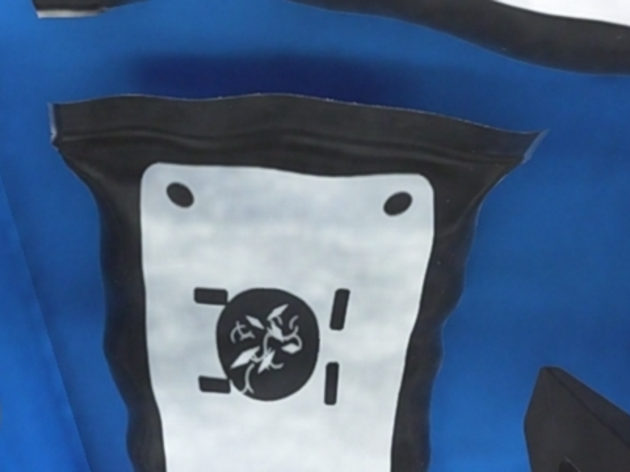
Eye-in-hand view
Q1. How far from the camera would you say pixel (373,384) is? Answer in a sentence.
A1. Pixel (373,384) appears at a camera distance of 14.8 cm.

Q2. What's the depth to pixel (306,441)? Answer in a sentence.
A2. Measured from the camera, pixel (306,441) is 15.7 cm away.

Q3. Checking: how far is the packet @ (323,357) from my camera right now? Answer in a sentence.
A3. The z-distance from the camera to the packet @ (323,357) is 14.4 cm.

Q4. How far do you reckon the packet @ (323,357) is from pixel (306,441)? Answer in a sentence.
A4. Pixel (306,441) lies at a distance from the packet @ (323,357) of about 2.6 cm.

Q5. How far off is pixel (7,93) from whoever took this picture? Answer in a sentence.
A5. Pixel (7,93) sits 14.1 cm from the camera.

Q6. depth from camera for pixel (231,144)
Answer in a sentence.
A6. The depth of pixel (231,144) is 12.5 cm.

